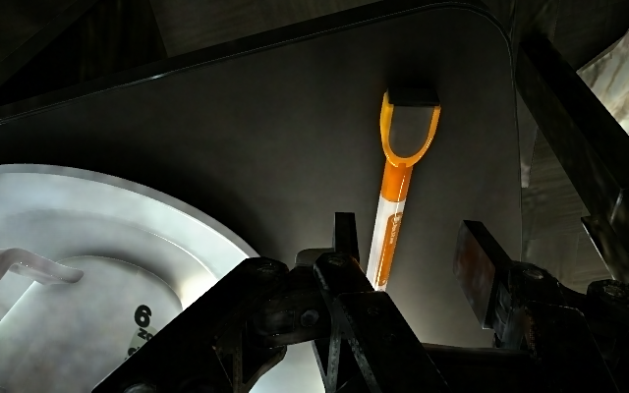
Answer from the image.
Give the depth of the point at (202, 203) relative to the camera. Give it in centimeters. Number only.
19.8

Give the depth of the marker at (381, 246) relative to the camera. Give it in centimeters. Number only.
19.5

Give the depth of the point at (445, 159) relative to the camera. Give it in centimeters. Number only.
17.6

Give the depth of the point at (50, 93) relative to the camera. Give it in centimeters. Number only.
18.0

